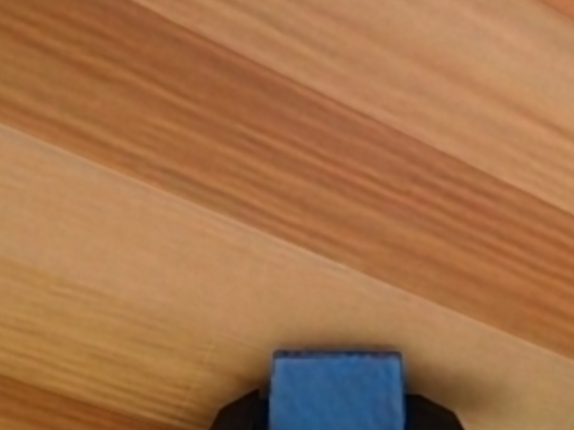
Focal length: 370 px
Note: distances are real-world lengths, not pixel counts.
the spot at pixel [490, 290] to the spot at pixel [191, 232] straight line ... 66 mm
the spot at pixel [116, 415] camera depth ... 102 mm
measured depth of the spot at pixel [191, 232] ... 80 mm
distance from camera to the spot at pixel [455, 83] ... 63 mm
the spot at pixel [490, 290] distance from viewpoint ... 80 mm
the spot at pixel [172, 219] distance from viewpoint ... 79 mm
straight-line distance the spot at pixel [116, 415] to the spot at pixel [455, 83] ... 110 mm
